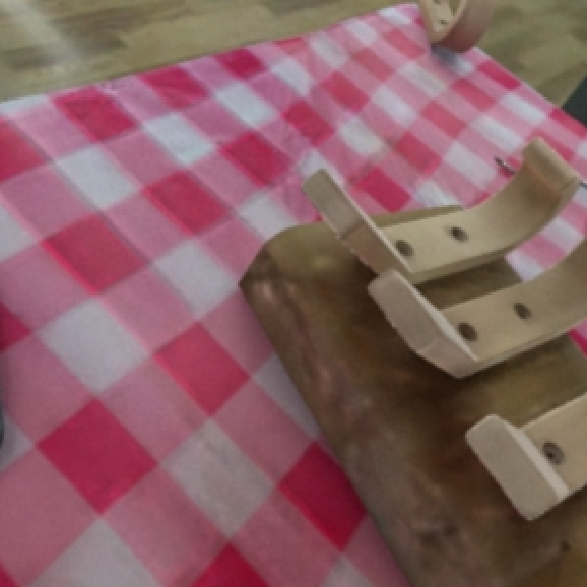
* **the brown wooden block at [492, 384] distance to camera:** 30 cm
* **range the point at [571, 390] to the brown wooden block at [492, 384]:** 4 cm
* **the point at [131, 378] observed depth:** 28 cm
